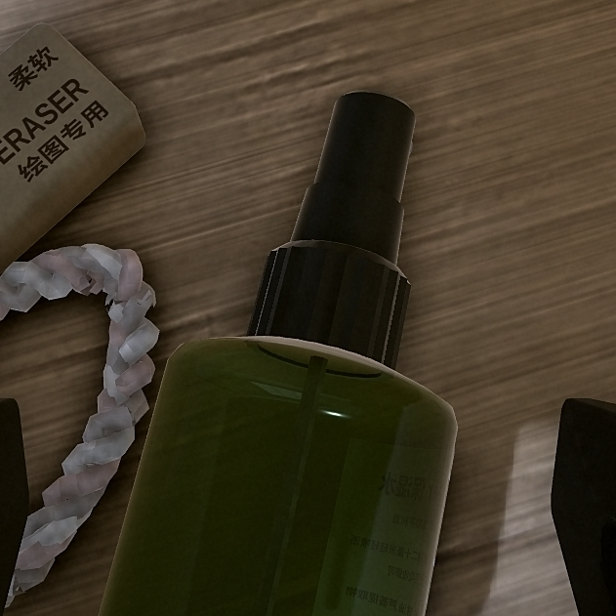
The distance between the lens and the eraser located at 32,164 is 14 centimeters.
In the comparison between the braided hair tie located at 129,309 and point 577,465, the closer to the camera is point 577,465.
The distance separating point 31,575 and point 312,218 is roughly 7 centimeters.
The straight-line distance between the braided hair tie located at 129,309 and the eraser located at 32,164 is 3 centimeters.
